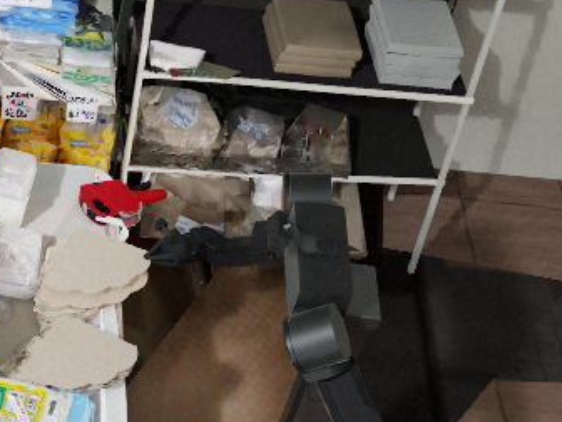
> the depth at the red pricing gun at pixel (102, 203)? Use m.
approximately 3.69m
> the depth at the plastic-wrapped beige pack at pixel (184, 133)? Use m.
approximately 4.31m
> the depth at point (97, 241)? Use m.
approximately 3.55m
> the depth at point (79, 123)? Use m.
approximately 4.21m
